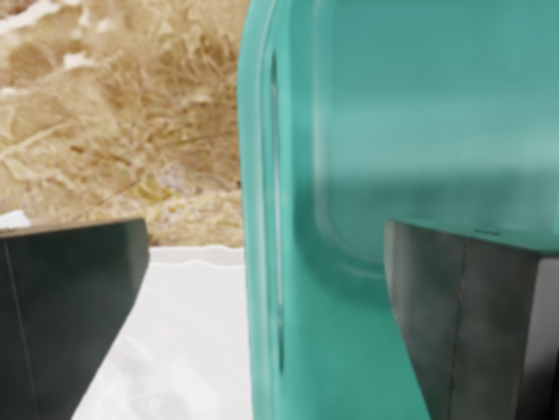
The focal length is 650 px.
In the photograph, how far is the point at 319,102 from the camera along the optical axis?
0.812 feet

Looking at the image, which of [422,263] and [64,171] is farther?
[64,171]

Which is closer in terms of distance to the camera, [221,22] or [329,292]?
[329,292]

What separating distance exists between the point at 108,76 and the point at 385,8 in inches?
5.08

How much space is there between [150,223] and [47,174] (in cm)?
5.2

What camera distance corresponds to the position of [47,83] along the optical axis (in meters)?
0.294

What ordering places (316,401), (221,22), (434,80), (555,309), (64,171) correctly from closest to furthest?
(555,309)
(316,401)
(434,80)
(221,22)
(64,171)

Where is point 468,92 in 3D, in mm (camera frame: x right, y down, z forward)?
(73, -46, 248)

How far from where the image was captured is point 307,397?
0.180m

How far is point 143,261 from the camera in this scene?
138 millimetres

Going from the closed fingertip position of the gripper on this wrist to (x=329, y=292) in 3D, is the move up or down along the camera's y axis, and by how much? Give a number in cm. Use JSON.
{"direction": "down", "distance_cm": 2.7}

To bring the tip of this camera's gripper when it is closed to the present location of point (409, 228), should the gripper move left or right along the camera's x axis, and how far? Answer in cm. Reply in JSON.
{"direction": "right", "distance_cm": 2.5}

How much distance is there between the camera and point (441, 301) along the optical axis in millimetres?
96

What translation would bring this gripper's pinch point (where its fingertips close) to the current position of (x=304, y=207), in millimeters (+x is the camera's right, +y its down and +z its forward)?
(13, -6, 119)

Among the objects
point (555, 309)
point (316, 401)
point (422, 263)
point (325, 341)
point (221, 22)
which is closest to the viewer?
point (555, 309)

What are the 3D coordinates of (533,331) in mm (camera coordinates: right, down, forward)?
(27, 13, 67)

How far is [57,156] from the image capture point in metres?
0.305

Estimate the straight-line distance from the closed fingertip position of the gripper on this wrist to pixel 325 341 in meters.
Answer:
0.090

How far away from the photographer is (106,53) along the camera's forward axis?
289 mm

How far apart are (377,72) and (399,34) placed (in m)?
0.016

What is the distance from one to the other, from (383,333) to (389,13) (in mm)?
119

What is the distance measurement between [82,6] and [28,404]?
0.739 feet

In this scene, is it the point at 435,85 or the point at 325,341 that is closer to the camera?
the point at 325,341

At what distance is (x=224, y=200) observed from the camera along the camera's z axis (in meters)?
0.314

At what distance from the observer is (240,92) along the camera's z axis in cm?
10.3

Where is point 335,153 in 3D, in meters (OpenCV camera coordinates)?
(0.022, -0.022, 0.255)

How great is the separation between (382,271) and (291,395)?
0.115 meters
